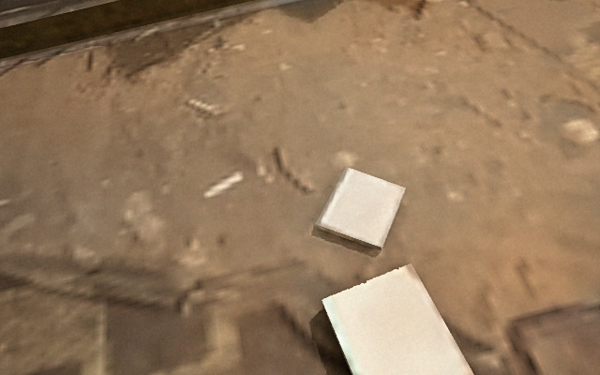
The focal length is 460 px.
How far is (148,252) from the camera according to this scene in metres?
0.144

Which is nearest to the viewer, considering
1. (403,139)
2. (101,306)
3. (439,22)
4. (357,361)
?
(357,361)

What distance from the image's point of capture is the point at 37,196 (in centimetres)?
16.1

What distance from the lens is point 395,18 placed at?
0.626 feet

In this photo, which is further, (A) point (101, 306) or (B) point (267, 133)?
(B) point (267, 133)

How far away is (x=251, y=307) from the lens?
5.16 inches

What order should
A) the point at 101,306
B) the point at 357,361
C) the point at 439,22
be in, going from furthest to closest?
the point at 439,22 > the point at 101,306 > the point at 357,361

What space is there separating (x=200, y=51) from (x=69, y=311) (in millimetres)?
114

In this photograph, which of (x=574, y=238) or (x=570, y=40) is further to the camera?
(x=570, y=40)

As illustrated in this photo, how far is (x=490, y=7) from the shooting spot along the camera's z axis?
0.188 meters

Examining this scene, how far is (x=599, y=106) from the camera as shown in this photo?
0.510ft

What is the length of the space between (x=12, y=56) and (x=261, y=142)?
13.0cm

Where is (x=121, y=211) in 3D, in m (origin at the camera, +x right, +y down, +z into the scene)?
(-0.060, 0.008, 0.154)

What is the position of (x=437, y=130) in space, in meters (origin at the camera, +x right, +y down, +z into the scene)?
(0.047, -0.020, 0.157)

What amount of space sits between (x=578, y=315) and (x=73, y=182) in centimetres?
16.4

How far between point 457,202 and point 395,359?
0.054 m

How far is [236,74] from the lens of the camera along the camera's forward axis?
0.601 feet

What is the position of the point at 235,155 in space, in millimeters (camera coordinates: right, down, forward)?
(-23, -11, 161)

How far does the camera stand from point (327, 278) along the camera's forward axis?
133 mm

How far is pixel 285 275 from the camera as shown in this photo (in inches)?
5.32

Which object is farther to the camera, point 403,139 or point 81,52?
point 81,52

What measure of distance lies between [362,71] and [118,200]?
10.1 cm

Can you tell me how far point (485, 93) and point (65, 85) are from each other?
0.167m
